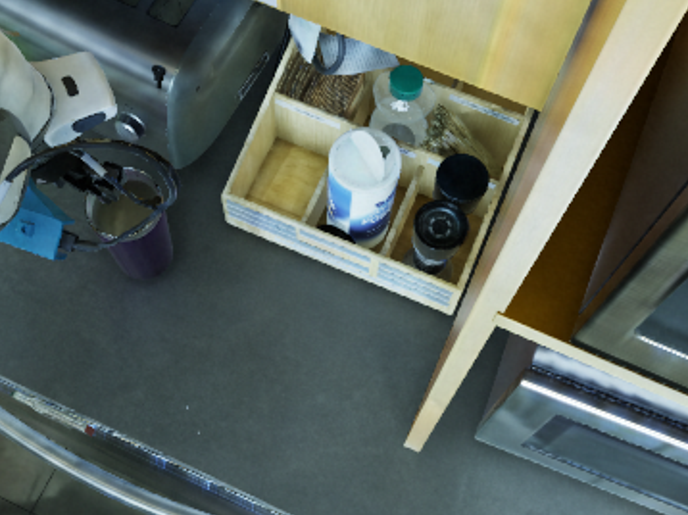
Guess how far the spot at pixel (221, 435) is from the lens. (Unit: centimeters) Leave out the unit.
110
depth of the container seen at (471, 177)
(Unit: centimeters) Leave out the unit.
105
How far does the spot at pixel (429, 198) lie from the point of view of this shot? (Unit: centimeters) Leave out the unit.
120
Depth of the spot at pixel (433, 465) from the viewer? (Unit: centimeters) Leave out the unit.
110
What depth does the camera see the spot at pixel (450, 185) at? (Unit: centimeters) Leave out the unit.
105
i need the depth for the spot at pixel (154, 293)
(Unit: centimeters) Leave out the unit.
116
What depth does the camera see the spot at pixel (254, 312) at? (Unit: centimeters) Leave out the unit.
115
